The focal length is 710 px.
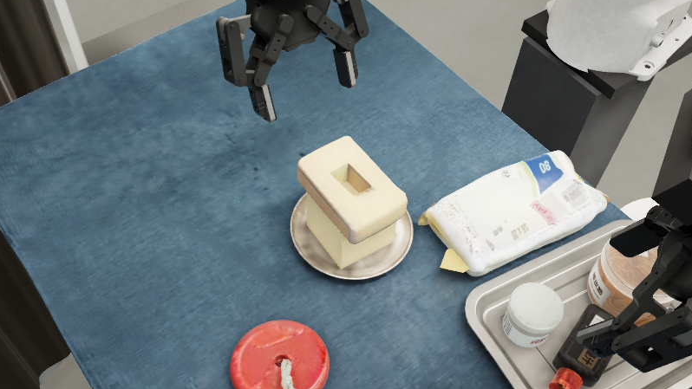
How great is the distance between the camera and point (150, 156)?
86.1 cm

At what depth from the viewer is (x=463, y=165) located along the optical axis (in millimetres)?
873

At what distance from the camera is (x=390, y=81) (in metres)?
0.960

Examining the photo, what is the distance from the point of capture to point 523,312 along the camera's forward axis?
2.275ft

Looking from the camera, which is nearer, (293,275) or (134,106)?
(293,275)

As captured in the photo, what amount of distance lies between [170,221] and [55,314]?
15.8 centimetres

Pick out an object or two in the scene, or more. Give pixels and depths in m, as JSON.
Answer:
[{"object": "small white jar", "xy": [516, 333], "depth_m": 0.710}, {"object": "small plate", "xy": [373, 262], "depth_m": 0.780}, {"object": "red round disc", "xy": [264, 379], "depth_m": 0.674}, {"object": "pale yellow block", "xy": [353, 210], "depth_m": 0.697}]

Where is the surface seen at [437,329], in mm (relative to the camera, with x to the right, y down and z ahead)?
(95, 140, 735)

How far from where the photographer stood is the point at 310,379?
0.674 meters

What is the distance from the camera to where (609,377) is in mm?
709

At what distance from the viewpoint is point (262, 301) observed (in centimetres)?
74.6

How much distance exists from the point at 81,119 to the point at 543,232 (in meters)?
0.579

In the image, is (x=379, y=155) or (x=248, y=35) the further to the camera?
(x=248, y=35)

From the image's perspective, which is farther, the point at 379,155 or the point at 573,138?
the point at 573,138

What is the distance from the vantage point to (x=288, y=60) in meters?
0.977

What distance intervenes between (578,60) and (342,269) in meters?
0.457

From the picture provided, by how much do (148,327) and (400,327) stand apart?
259mm

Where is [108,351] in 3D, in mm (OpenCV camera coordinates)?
(-238, 157, 704)
